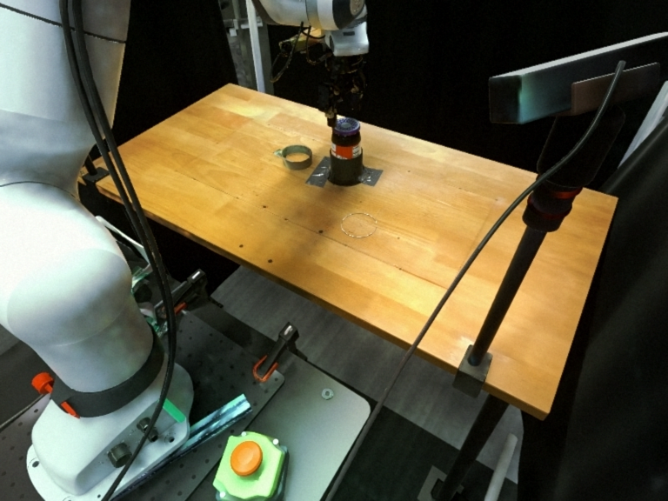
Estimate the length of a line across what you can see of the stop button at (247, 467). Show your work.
Actual span: about 9.3 cm
Edge pixels: (220, 464), (286, 473)
Apparent span = sqrt((286 - 220)^2 + (473 - 464)^2) = 67 px
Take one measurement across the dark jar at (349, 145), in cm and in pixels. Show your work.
Actual span: about 6.8 cm
Edge pixels: (331, 145), (360, 145)
Apparent span = 360 - 331 = 29 px
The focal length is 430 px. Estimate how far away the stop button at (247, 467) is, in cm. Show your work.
Depth = focal length * actual span / apparent span = 430 * 9.3 / 67 = 59.7 cm
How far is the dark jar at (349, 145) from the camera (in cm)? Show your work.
Depth = focal length * actual span / apparent span = 430 * 6.8 / 29 = 100.8 cm
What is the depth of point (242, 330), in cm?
78.3
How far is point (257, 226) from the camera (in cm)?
95.3
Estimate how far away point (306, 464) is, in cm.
62.1
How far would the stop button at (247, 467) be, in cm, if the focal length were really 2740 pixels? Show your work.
Depth = focal length * actual span / apparent span = 2740 * 9.3 / 67 = 380.3 cm
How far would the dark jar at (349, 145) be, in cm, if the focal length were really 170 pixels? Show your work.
Depth = focal length * actual span / apparent span = 170 * 6.8 / 29 = 39.9 cm
